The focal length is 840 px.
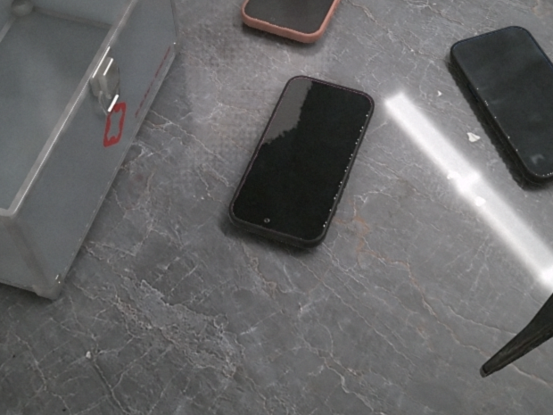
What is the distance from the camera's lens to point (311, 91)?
2.229 feet

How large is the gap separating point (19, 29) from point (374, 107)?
1.023 ft

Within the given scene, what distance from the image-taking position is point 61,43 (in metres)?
0.71

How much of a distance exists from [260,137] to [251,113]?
3.6cm

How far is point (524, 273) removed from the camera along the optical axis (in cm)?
60.4

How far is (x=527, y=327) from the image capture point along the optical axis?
0.43 m

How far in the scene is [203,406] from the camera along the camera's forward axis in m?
0.56

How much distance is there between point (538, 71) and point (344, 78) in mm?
160

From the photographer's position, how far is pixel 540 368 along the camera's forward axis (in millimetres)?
567

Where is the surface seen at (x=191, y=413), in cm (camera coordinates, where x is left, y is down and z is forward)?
(5.6, 13.5, 55.3)

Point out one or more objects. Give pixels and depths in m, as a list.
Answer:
- pink phone case [279, 30]: 0.713 m
- black rounded rectangle [260, 231]: 0.611 m

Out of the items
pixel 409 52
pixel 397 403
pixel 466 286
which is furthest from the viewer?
pixel 409 52

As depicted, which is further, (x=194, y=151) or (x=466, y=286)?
(x=194, y=151)

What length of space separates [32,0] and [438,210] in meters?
0.39

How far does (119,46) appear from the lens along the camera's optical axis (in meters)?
0.59

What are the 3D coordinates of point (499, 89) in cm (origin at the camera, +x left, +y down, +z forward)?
(-18.1, -9.6, 67.8)

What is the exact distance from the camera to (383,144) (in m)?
0.66

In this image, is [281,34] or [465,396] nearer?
[465,396]
